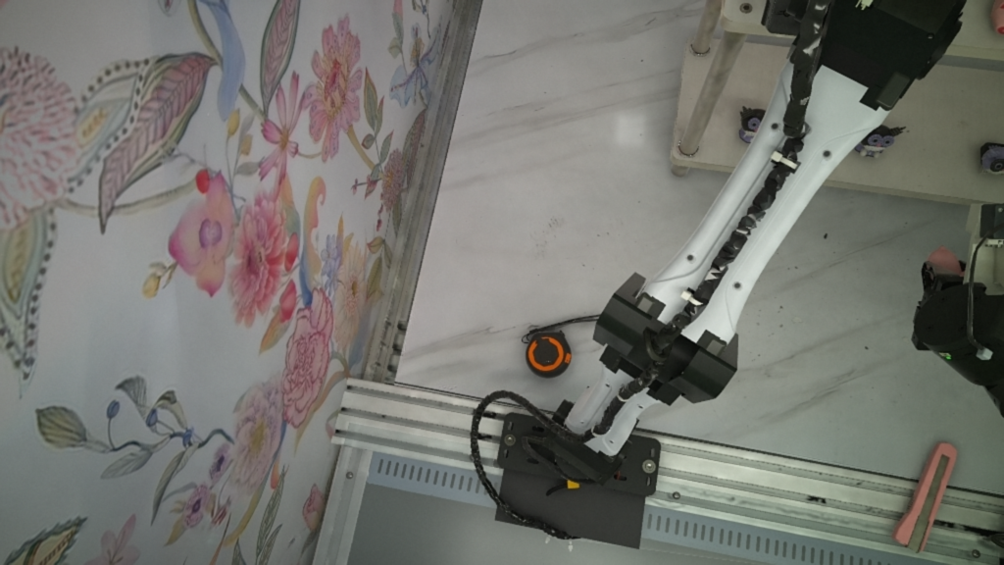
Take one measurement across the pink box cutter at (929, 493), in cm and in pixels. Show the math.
Real size ≈ 13.9 cm
Opposite edges: (904, 546), (953, 446)
Size in the image = √((953 - 904)² + (546 - 446)²) = 111 px
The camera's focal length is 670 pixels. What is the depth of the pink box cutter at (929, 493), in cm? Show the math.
Distance = focal length × real size / size in the image = 670 × 13.9 / 111 = 83.9 cm
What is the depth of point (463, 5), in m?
1.135
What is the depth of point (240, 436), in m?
0.644
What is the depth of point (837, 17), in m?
0.372
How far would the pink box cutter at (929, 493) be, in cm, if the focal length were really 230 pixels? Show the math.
Distance = focal length × real size / size in the image = 230 × 13.9 / 111 = 28.8 cm
